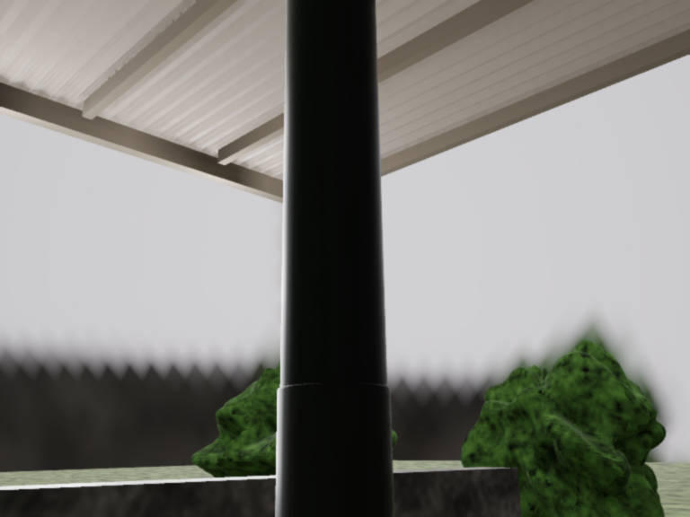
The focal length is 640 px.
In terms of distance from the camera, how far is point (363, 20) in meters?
0.280

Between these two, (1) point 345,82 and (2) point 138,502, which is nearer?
(1) point 345,82

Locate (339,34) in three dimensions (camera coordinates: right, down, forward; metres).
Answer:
(-0.002, -0.095, 0.271)

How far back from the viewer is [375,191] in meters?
0.261

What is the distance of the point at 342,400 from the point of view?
228 mm

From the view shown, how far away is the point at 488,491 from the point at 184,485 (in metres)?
0.740

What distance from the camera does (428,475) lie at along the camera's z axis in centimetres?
139.6

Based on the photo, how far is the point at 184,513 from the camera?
1080 millimetres

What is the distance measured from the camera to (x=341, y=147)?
25.7cm

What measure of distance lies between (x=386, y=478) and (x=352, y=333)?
2.10 inches

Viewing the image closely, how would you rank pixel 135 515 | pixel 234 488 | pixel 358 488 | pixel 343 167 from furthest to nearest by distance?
pixel 234 488
pixel 135 515
pixel 343 167
pixel 358 488

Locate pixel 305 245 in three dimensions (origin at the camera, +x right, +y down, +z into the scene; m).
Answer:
(-0.015, -0.005, 0.248)

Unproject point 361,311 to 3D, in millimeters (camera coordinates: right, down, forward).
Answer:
(6, 20, 241)

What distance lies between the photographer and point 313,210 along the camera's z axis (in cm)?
25.0

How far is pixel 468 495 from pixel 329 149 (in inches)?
53.41

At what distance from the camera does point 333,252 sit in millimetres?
244

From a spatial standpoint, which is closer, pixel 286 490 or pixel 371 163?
pixel 286 490

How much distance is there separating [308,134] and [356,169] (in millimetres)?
25

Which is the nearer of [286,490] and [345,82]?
[286,490]

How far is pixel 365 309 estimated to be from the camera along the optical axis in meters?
0.242

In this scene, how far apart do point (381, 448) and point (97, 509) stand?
0.931m

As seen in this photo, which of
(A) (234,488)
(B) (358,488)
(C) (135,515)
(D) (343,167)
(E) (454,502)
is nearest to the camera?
(B) (358,488)

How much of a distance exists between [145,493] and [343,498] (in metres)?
0.945
